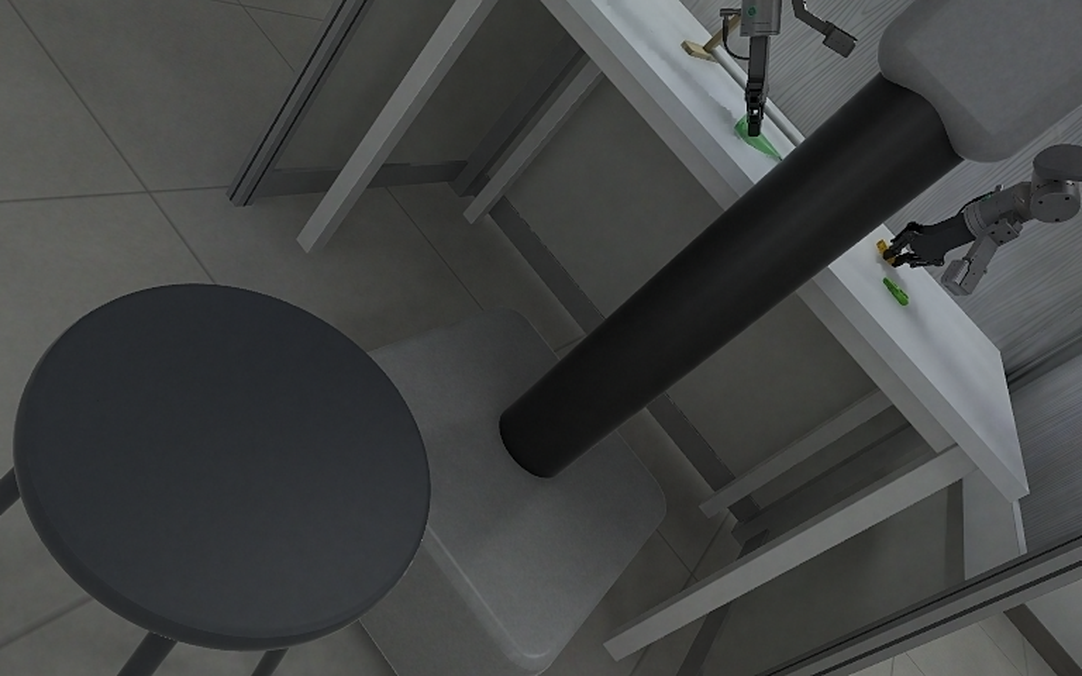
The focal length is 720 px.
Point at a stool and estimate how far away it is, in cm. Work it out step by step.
Position in the image: (274, 465)
Opposite edges: (94, 308), (331, 633)
Apparent span = √((331 - 94)² + (633 - 308)²) = 402 px
Physical span ≈ 30.1 cm
Depth = focal length · physical span / apparent span = 720 · 30.1 / 402 = 53.9 cm
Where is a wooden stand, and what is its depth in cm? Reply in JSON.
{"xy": [705, 51], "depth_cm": 132.1}
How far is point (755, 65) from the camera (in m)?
1.067
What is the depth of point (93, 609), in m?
0.836
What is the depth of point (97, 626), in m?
0.828
